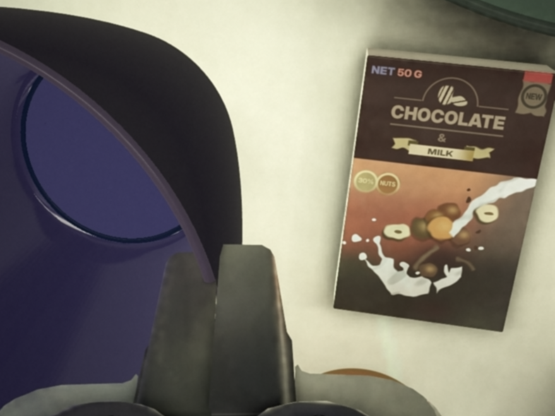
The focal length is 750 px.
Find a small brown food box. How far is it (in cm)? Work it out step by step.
Position in the image: (453, 162)
Edges: (427, 321), (463, 56)
Apparent span = √((463 − 427)² + (321 − 56)²) = 267 px
True span ≈ 7.5 cm
Distance from the camera = focal length × true span / apparent span = 750 × 7.5 / 267 = 21.1 cm
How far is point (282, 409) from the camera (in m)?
0.054
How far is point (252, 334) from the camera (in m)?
0.069
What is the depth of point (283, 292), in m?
0.240
